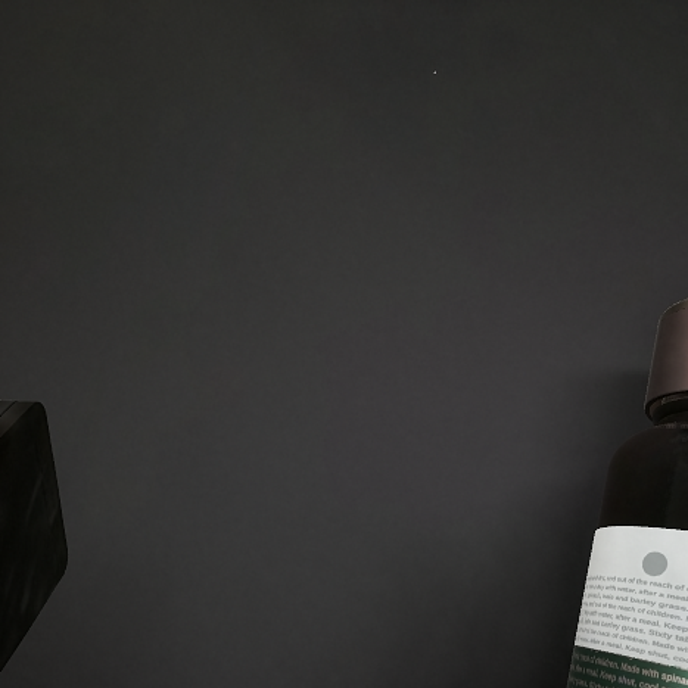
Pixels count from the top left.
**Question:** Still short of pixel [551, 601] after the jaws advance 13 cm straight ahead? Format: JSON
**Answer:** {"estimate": false}

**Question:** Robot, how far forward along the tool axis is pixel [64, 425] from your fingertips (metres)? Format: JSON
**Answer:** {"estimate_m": 0.085}

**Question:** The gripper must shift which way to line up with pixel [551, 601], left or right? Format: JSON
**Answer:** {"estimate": "right"}

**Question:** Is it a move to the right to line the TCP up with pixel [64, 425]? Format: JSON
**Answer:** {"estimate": false}

